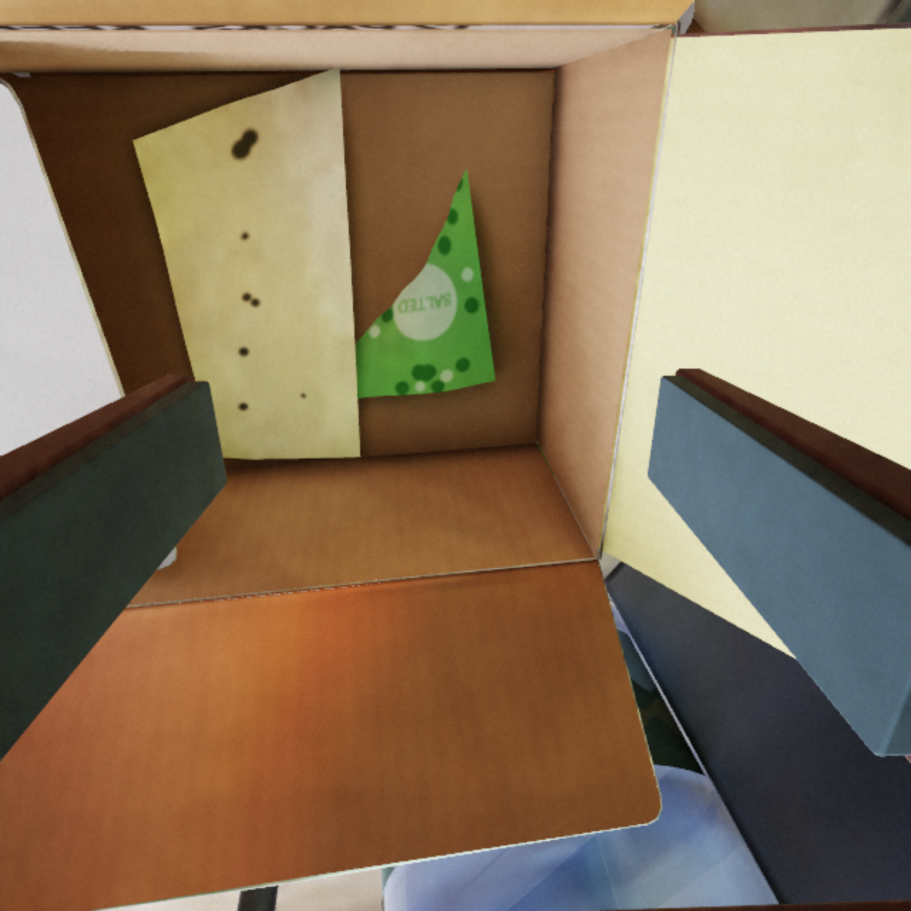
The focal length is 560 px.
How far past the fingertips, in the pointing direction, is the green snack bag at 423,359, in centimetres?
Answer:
19.8
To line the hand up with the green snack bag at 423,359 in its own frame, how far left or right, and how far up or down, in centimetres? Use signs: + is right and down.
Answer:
[-0.9, 3.6]
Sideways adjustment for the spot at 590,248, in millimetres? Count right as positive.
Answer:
65
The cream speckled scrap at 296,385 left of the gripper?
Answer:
Yes
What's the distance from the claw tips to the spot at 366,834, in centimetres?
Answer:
17.5
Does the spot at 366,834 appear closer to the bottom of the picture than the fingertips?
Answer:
Yes
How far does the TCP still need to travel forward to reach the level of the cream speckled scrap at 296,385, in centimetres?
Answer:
19.3
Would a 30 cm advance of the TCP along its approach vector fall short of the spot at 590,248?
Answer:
No
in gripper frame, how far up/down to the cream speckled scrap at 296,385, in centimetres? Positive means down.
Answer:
4.8
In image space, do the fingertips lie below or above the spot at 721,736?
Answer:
Above
